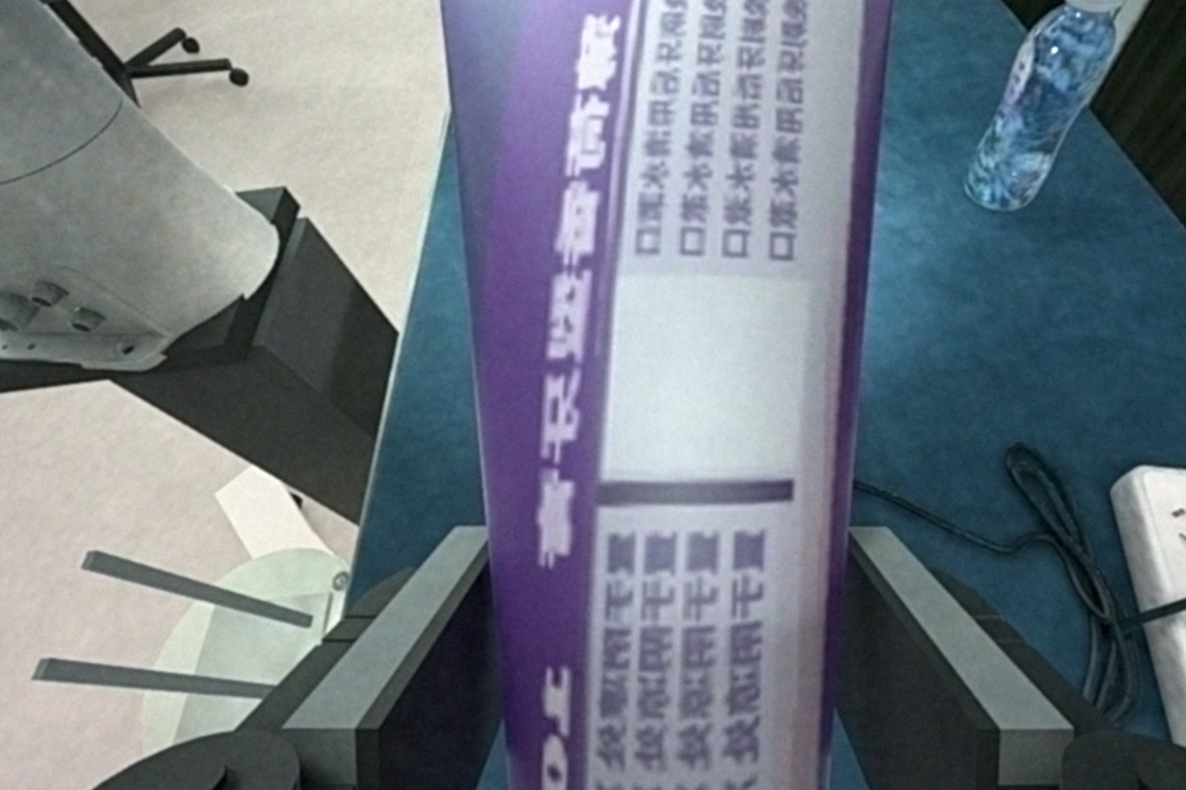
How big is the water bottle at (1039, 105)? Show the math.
Real size ≈ 14.7 cm
Opposite edges: (989, 208), (1087, 10)
Apparent size = sqrt((1087 - 989)^2 + (208 - 10)^2) = 221 px
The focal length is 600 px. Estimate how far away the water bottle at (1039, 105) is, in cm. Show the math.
Depth = focal length * real size / apparent size = 600 * 14.7 / 221 = 39.9 cm
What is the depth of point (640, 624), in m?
0.056
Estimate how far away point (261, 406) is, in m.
0.538
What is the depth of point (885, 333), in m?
0.425
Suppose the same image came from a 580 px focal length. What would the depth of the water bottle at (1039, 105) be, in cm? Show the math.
Depth = focal length * real size / apparent size = 580 * 14.7 / 221 = 38.6 cm
